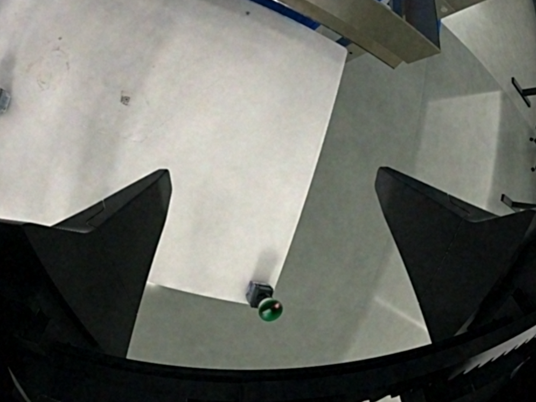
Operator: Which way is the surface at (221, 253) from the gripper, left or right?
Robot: left
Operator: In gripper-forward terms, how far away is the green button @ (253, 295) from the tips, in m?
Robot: 0.186
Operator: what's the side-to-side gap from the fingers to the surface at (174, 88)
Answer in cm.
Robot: left 13.1
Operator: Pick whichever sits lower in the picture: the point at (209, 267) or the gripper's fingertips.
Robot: the point at (209, 267)
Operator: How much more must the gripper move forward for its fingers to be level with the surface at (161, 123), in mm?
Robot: 304
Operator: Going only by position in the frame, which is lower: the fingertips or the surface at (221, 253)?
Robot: the surface at (221, 253)
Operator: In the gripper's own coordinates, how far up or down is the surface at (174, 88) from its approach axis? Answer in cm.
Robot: down 2.7
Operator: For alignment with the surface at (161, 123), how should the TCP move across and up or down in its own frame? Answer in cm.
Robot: left 14.9, down 7.5
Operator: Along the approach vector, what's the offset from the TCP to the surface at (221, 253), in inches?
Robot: 9.3
